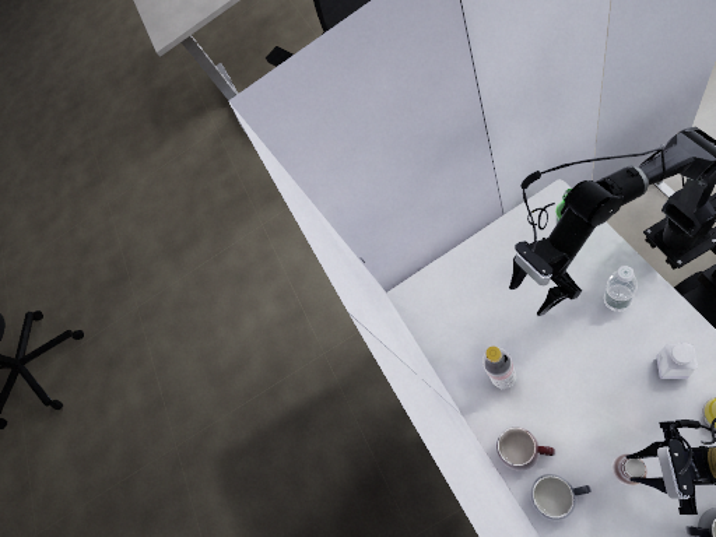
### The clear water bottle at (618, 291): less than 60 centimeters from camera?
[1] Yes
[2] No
2

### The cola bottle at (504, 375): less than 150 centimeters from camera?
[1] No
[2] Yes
2

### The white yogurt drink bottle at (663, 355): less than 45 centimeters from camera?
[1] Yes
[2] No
2

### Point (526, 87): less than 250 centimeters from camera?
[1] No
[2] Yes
2

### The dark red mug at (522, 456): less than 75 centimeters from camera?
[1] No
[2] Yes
1

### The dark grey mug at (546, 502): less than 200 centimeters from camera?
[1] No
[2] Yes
2

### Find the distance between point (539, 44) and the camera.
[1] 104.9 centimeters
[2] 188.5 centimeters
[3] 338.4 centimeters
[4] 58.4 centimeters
1

